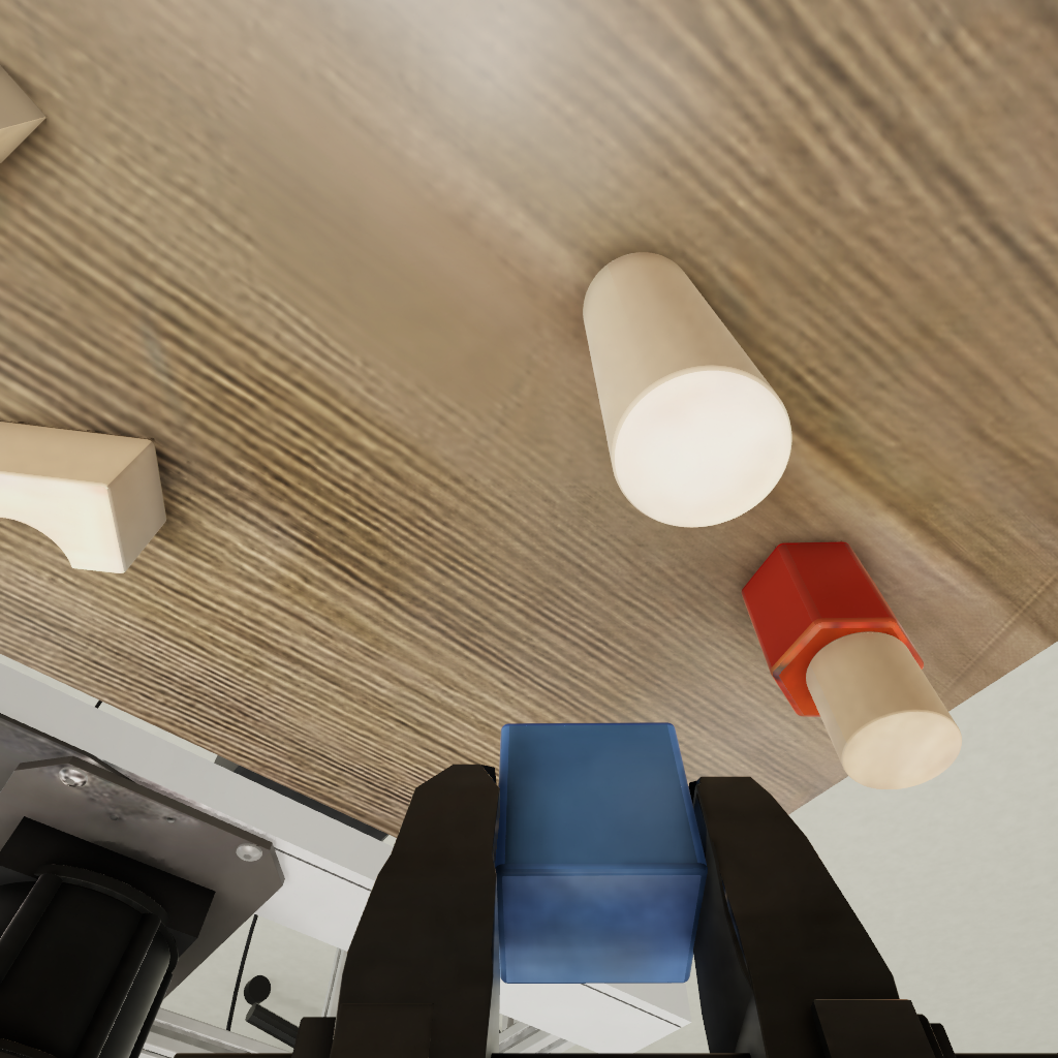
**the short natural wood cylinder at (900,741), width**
28 millimetres

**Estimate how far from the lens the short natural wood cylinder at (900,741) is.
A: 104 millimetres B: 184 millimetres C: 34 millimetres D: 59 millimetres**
B: 184 millimetres

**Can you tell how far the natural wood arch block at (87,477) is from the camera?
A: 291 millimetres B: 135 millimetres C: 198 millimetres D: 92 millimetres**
C: 198 millimetres

